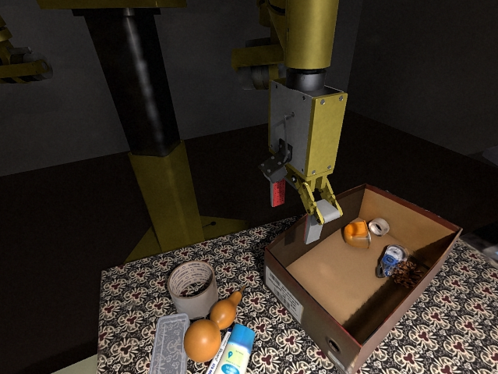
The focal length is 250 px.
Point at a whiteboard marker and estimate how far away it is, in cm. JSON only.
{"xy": [212, 369], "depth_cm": 36.4}
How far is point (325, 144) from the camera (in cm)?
27.2
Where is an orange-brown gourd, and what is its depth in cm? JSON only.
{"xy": [202, 330], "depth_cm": 36.7}
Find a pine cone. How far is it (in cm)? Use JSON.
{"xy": [409, 280], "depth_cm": 46.5}
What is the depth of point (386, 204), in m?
0.561
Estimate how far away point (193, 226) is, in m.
1.037
